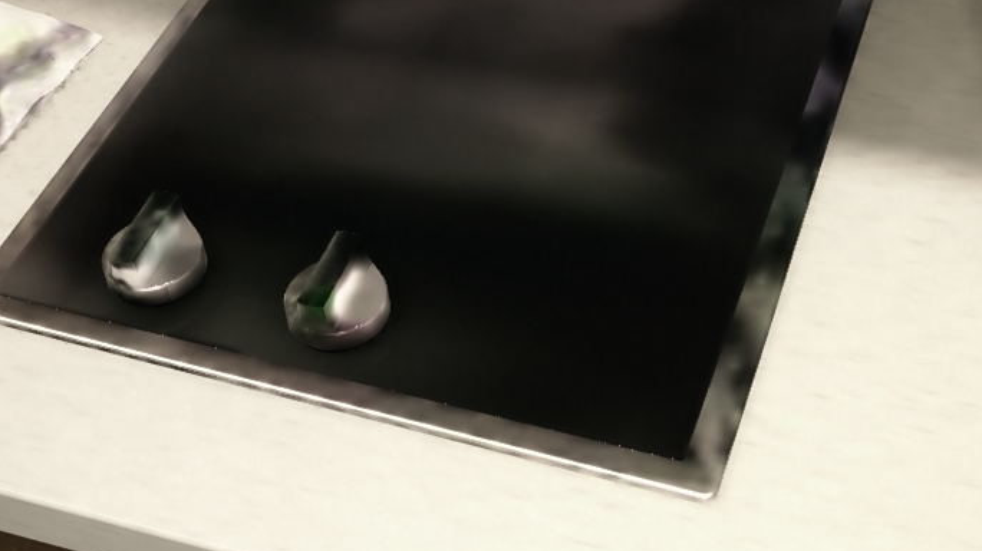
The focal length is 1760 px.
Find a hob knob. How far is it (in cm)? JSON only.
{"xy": [171, 253], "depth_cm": 68.7}
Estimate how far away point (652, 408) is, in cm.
64.1
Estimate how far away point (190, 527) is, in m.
0.618
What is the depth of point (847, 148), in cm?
74.0
